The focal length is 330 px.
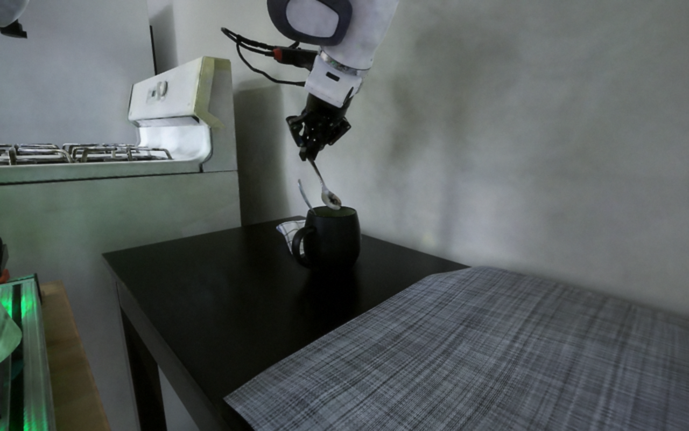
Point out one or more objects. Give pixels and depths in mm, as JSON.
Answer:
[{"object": "black cup", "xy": [337, 253], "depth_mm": 563}, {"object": "burner grate", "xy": [70, 159], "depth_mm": 776}, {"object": "spoon", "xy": [332, 199], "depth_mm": 647}]

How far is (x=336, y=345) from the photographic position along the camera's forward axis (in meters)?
0.377

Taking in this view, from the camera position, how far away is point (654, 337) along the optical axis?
1.158 ft

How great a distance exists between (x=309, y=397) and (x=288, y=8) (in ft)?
1.473

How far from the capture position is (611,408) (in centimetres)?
27.4

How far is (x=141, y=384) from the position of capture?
0.720 m

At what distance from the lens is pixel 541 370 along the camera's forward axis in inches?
12.67

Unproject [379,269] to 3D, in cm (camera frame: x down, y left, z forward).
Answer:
(10.0, -6.5, 62.2)

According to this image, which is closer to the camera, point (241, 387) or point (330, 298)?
point (241, 387)

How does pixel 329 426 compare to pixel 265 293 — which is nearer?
pixel 329 426

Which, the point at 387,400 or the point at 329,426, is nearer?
the point at 329,426

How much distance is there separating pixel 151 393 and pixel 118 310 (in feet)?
0.679

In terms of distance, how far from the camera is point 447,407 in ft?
0.951

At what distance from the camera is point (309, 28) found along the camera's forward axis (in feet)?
1.462

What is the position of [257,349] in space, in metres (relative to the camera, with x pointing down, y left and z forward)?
(0.155, 0.100, 0.385)

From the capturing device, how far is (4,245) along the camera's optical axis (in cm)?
54.3

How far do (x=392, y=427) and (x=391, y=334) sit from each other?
0.432ft

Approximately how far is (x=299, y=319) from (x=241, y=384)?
0.421 ft
